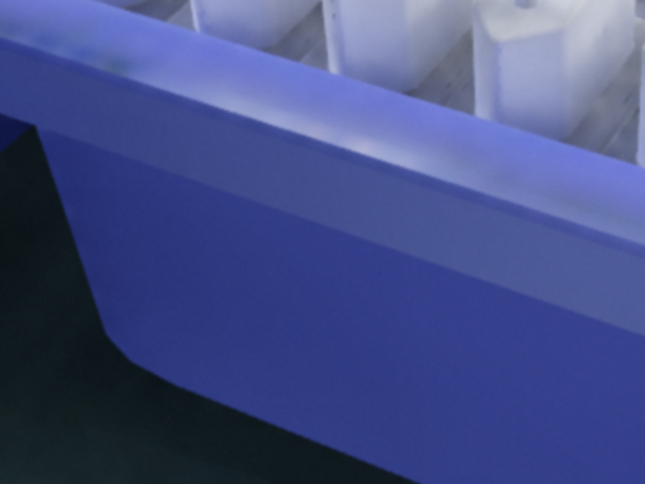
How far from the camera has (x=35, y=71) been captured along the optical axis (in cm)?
21.8

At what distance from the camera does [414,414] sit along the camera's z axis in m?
0.24

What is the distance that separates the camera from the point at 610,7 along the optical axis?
0.22m

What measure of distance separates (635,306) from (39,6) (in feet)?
0.30

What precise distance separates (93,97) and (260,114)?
0.085ft

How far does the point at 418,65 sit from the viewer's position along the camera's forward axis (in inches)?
9.09

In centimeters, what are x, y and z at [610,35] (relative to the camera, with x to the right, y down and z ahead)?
(4.0, -2.8, 22.5)

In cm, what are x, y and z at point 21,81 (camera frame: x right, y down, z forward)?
(-4.0, -2.1, 22.2)

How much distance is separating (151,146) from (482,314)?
49 mm

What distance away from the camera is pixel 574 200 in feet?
0.60

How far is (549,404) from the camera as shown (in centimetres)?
22.5

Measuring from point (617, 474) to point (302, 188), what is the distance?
2.47 inches

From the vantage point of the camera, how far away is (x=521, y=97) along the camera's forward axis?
0.21 metres

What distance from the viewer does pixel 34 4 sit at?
223mm

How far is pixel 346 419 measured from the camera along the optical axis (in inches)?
10.07

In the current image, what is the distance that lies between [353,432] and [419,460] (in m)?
0.01

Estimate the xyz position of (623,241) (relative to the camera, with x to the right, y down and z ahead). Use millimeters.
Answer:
(33, 0, 180)

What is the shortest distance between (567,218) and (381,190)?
0.080 ft
